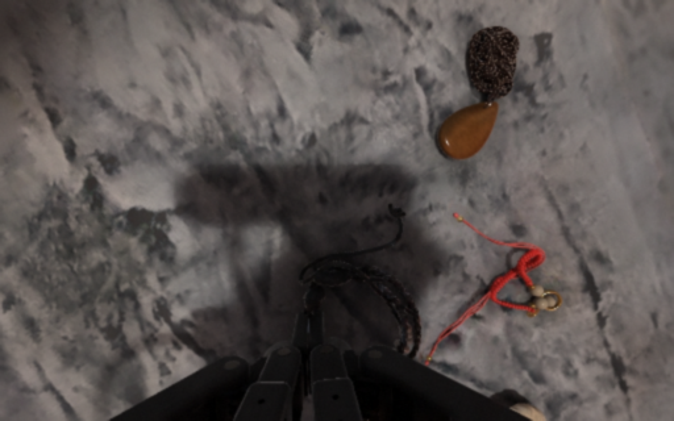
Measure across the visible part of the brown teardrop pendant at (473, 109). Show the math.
True size ≈ 7.1 cm
Endpoints: (457, 158), (503, 27)
Apparent size = √((503 − 457)² + (158 − 27)²) = 139 px
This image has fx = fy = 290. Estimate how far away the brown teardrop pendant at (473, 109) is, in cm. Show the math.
Distance from the camera = focal length × true size ÷ apparent size = 290 × 7.1 ÷ 139 = 14.8 cm
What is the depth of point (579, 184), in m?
0.17
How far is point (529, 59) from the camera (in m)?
0.16
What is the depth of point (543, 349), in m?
0.18
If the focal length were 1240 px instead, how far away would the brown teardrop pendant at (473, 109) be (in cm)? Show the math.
Distance from the camera = focal length × true size ÷ apparent size = 1240 × 7.1 ÷ 139 = 63.3 cm
